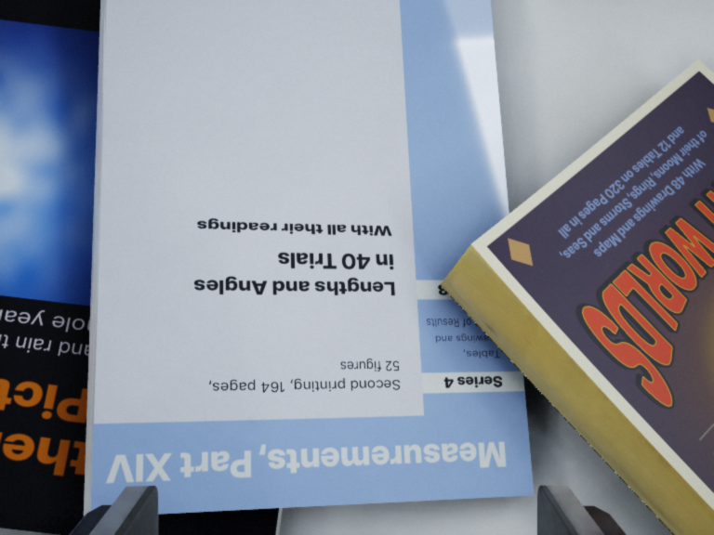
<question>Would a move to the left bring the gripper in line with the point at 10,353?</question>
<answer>Yes.</answer>
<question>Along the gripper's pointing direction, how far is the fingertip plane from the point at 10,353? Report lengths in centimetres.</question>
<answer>Roughly 9.4 centimeters.</answer>
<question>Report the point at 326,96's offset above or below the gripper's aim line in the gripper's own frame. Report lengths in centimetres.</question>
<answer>Up 10.7 centimeters.</answer>
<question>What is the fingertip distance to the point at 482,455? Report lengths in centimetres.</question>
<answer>Roughly 9.6 centimeters.</answer>
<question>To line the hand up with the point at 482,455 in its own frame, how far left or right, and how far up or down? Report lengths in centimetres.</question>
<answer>Right 4.4 centimeters / down 1.6 centimeters.</answer>
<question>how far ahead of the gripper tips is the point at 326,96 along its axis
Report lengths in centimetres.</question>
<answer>Roughly 11.8 centimeters.</answer>
